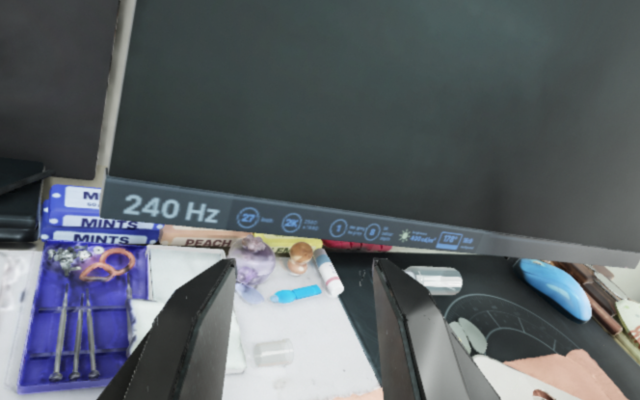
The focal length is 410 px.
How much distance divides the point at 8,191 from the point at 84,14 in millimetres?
146

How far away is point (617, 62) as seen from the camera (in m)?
0.321

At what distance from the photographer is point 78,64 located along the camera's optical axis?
330 millimetres

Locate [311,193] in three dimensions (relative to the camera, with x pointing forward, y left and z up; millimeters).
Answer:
(235, 5, 4)

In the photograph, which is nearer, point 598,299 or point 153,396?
point 153,396

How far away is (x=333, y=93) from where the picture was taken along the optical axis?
0.717 ft

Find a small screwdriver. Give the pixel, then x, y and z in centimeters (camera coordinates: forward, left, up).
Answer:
[76, 376], at (24.8, 15.2, -11.0)

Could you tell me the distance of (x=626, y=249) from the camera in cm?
45.1

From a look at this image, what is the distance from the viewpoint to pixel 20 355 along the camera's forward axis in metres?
0.251

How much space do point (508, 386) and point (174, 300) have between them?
420mm

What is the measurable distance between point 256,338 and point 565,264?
1.864 feet

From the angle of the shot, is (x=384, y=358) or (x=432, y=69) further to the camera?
(x=432, y=69)

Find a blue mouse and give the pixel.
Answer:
(566, 302)

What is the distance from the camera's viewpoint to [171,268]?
0.345m

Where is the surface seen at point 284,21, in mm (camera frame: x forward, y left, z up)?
(194, 17, 84)

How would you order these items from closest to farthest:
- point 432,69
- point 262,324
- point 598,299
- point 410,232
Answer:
1. point 432,69
2. point 410,232
3. point 262,324
4. point 598,299

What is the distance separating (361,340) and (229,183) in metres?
0.239

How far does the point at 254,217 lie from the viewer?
22.1cm

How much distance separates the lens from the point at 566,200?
0.360m

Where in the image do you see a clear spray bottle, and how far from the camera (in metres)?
(447, 278), 0.470 metres
